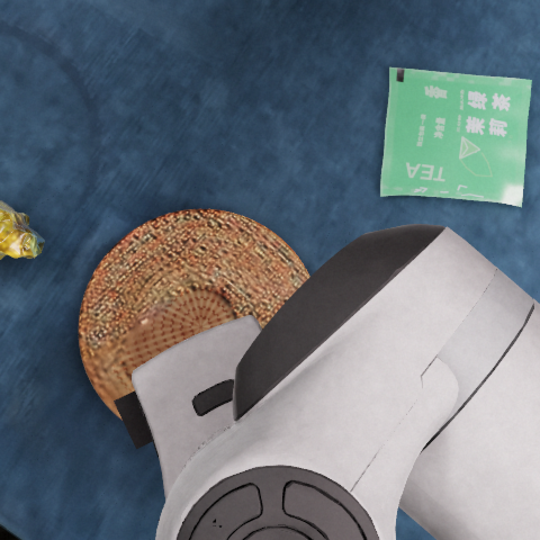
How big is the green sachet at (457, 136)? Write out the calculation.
Physical size ≈ 9.6 cm
Edges: (384, 131), (526, 142)
Apparent size = √((526 − 384)² + (142 − 131)²) = 142 px
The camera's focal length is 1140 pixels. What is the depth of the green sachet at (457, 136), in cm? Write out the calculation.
Distance from the camera = focal length × physical size ÷ apparent size = 1140 × 9.6 ÷ 142 = 77.1 cm
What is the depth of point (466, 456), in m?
0.402
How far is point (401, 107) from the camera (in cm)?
76.5
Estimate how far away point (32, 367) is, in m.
0.731
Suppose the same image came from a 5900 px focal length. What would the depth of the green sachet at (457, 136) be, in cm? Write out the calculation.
Distance from the camera = focal length × physical size ÷ apparent size = 5900 × 9.6 ÷ 142 = 398.9 cm
